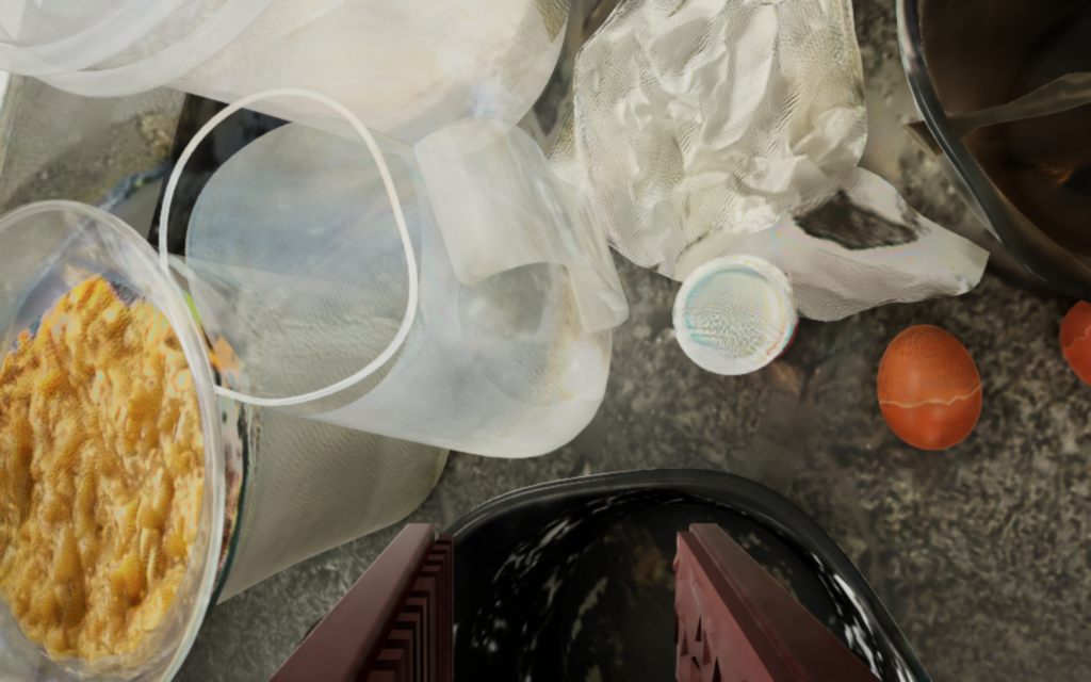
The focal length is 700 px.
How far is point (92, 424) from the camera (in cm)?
30.6
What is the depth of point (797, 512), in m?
0.22
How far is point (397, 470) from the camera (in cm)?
42.1
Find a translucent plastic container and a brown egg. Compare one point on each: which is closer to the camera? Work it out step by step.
Translucent plastic container: at (484, 286), depth: about 26.2 cm
Brown egg: at (937, 358), depth: about 31.6 cm
Compare the depths: 26.2 < 31.6
Answer: translucent plastic container
